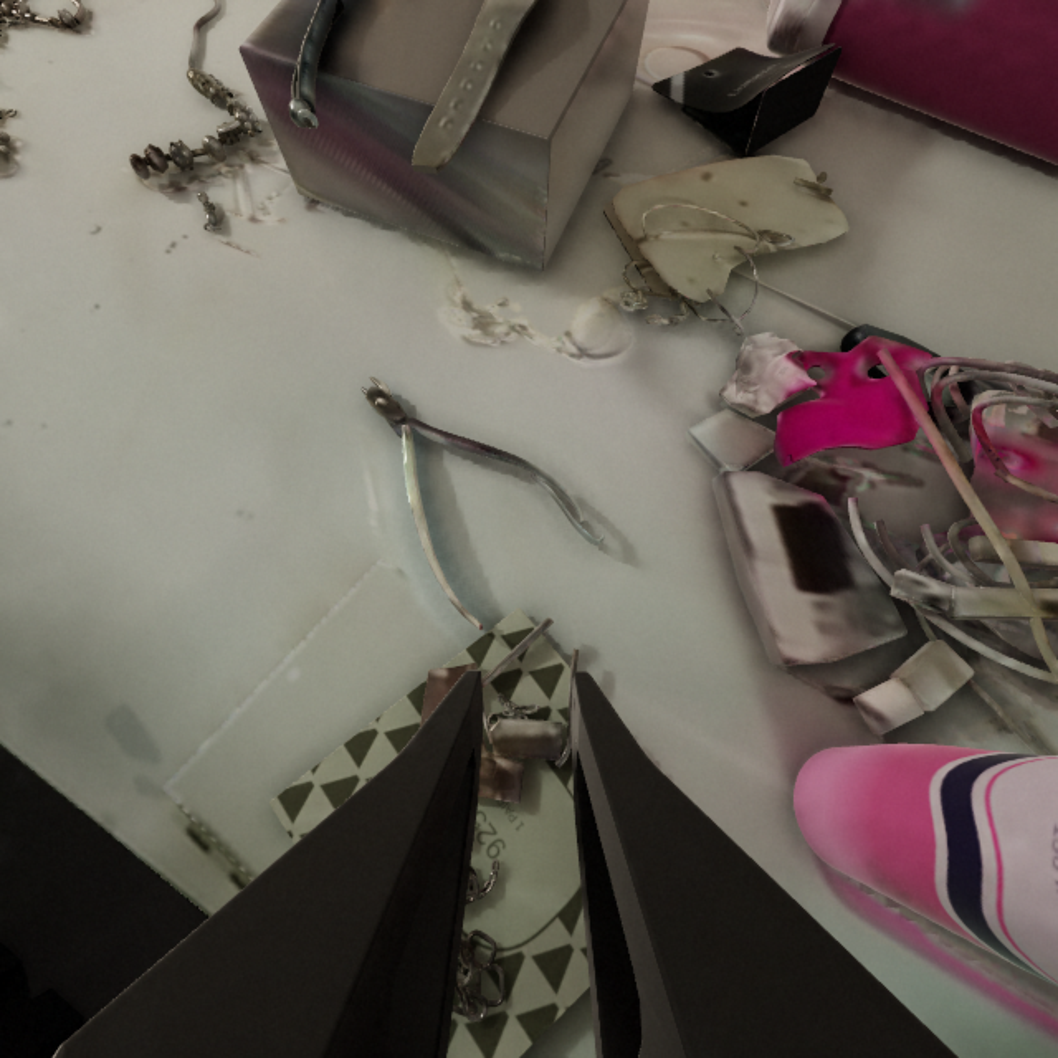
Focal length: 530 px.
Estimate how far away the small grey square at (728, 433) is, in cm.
19.6
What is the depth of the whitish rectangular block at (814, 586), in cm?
17.4
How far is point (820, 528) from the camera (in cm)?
18.1
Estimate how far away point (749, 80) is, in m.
0.25
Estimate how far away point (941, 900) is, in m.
0.10
